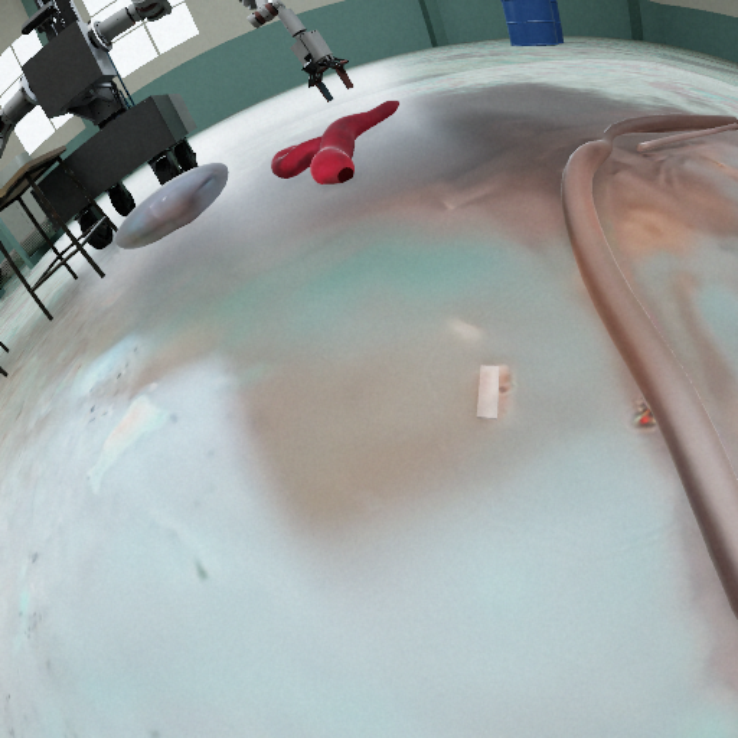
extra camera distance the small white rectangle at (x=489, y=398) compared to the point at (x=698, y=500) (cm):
11.0
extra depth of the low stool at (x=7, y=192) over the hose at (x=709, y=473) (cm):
42.4
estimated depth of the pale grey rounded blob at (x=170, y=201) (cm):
71.3
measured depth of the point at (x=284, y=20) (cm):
57.7
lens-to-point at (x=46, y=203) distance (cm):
64.0
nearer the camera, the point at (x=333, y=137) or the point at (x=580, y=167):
point at (x=580, y=167)
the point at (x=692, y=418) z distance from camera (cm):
15.4
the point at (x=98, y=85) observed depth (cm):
75.0
